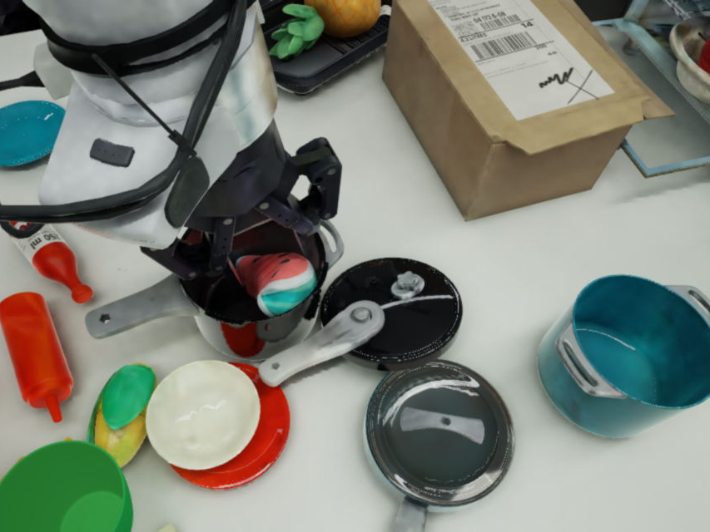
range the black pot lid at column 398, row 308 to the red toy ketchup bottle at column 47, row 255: 30.3 centimeters
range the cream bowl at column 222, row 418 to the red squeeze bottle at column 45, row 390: 13.2 centimeters
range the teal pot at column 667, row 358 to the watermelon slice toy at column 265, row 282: 34.5 centimeters
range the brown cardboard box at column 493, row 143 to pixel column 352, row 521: 32.8 centimeters
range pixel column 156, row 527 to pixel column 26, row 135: 42.5 centimeters
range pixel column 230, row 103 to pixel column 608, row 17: 73.2 centimeters
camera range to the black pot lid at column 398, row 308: 47.1 centimeters
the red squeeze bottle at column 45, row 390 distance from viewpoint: 41.0 centimeters
